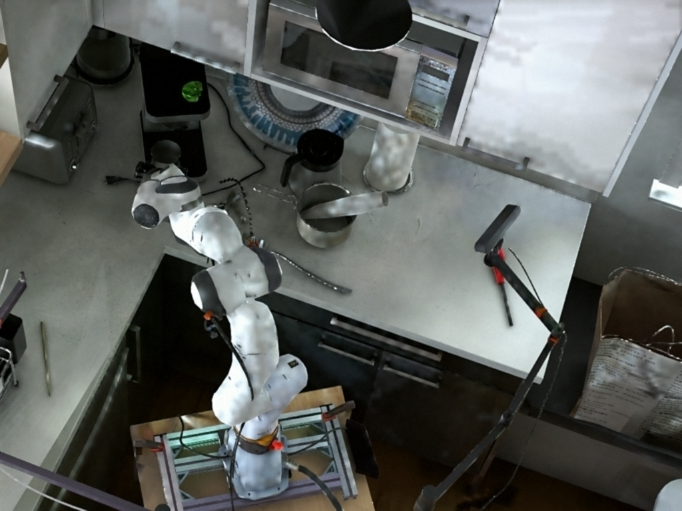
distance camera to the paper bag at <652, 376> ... 3.76 meters
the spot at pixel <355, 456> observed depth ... 3.67 meters
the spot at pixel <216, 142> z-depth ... 4.00 meters
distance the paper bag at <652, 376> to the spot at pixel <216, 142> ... 1.44 meters
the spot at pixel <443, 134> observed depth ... 3.46 meters
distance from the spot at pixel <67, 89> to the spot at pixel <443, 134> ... 1.10 meters
